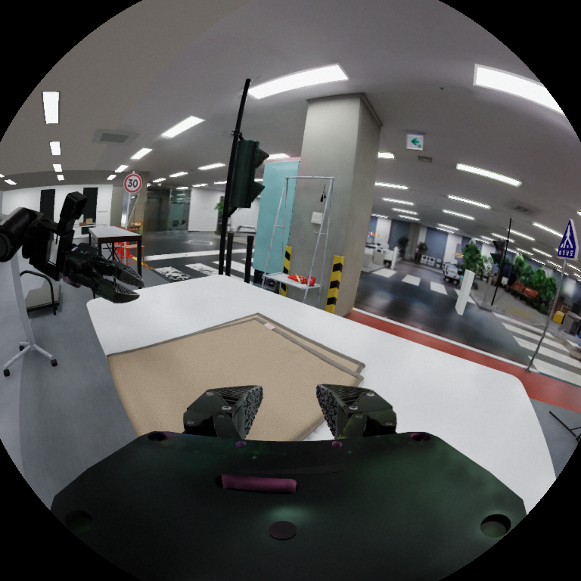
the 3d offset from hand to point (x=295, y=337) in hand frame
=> 1.2 centimeters to the right, then 1.6 centimeters up, then 35.1 centimeters forward
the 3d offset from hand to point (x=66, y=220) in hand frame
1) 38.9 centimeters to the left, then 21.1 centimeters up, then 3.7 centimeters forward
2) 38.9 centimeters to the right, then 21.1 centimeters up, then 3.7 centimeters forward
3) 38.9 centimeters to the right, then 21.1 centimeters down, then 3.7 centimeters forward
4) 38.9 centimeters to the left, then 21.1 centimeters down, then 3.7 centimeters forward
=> 1) 38.9 centimeters to the left, then 21.1 centimeters up, then 3.7 centimeters forward
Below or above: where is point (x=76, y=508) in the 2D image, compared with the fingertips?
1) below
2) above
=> 1) below
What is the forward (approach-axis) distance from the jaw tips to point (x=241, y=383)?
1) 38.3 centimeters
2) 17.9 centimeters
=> 2) 17.9 centimeters
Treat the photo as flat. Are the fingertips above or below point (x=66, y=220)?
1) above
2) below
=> 2) below
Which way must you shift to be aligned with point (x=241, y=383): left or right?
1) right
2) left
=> 2) left
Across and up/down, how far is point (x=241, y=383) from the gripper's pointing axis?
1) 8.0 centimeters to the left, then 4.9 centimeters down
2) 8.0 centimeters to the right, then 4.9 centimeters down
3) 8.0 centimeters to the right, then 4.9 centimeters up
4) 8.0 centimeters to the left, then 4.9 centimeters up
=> 1) 8.0 centimeters to the left, then 4.9 centimeters down
